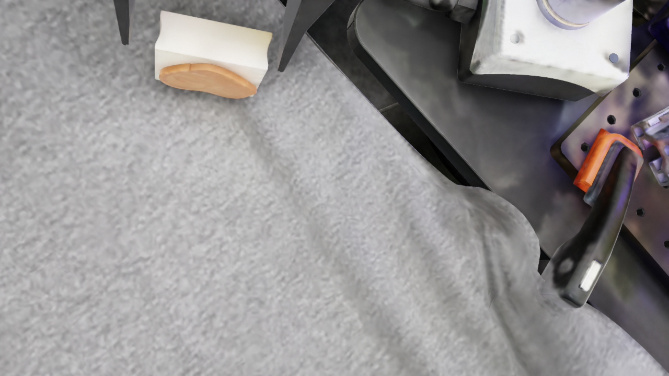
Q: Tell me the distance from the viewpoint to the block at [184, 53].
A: 31.2 cm
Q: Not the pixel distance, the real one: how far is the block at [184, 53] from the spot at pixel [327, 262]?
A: 13.2 cm
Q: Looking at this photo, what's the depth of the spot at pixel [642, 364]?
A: 38.3 cm
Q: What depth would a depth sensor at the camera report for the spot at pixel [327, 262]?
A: 36.9 cm
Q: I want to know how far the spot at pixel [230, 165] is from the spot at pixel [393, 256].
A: 10.1 cm
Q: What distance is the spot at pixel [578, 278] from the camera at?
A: 35.7 cm
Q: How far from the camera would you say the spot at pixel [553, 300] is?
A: 37.1 cm
